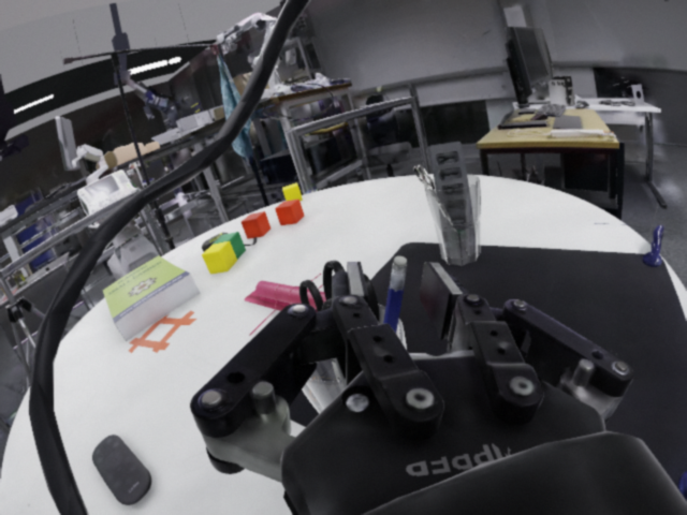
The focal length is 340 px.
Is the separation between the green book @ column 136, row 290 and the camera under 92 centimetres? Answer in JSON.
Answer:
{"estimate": true}
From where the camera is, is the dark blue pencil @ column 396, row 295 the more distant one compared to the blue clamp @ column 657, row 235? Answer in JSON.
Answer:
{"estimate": false}
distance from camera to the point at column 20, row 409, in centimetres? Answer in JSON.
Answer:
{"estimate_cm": 37.6}
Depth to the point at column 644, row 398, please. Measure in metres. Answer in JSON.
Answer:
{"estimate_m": 0.192}
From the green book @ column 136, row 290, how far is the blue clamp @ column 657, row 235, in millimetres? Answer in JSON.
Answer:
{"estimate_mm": 913}
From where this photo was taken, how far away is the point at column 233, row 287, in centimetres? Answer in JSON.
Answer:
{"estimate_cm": 60.5}
